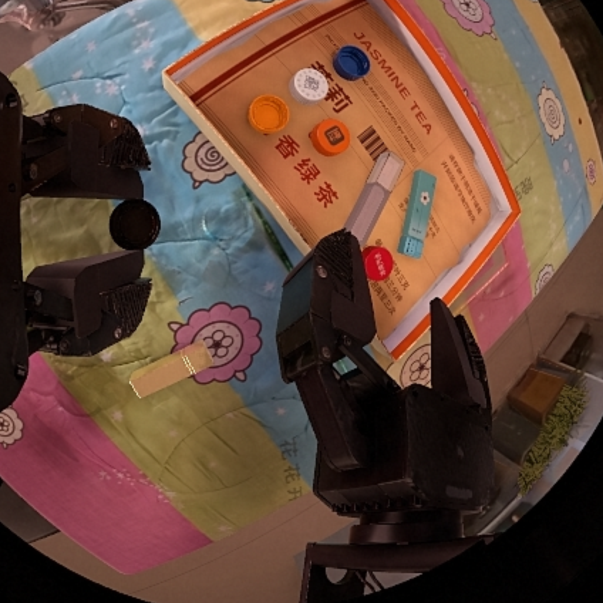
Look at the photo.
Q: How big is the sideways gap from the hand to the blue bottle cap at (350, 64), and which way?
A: 5.6 inches right
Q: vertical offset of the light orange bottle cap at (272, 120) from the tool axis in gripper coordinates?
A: 3.3 inches up
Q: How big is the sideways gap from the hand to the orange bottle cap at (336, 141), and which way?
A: 4.9 inches right
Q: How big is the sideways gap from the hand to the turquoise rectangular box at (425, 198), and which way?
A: 8.4 inches right
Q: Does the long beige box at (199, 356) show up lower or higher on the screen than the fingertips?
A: Lower
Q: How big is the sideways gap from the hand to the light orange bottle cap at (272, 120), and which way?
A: 2.9 inches right
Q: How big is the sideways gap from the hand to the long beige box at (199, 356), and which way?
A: 0.8 inches right
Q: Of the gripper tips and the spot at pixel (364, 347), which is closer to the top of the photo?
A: The gripper tips
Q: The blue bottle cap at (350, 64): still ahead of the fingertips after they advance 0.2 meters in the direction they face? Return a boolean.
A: False
